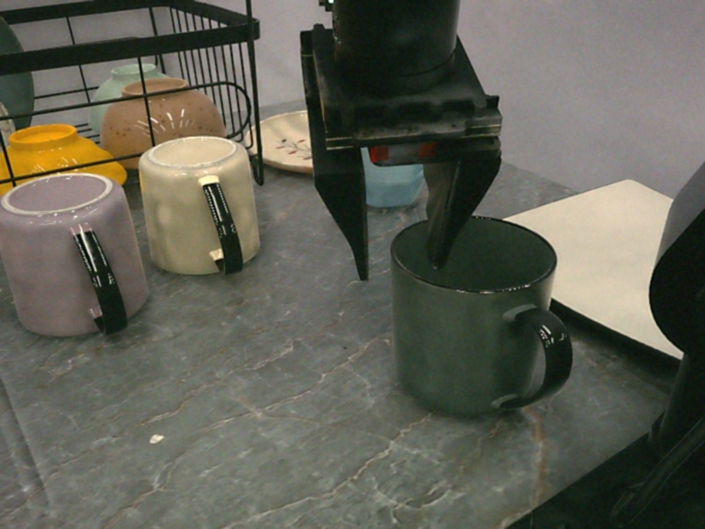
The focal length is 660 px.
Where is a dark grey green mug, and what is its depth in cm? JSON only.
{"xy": [469, 322], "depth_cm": 33.5}
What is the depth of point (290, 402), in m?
0.388
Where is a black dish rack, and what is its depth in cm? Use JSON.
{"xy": [54, 58], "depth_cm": 50.7}
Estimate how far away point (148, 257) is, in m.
0.546
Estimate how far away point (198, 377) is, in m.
0.410
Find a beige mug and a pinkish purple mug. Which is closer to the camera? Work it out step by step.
Beige mug: at (207, 235), depth ≈ 50.2 cm
Pinkish purple mug: at (72, 255), depth ≈ 42.3 cm
Depths: 42.3 < 50.2
Closer to the camera: pinkish purple mug
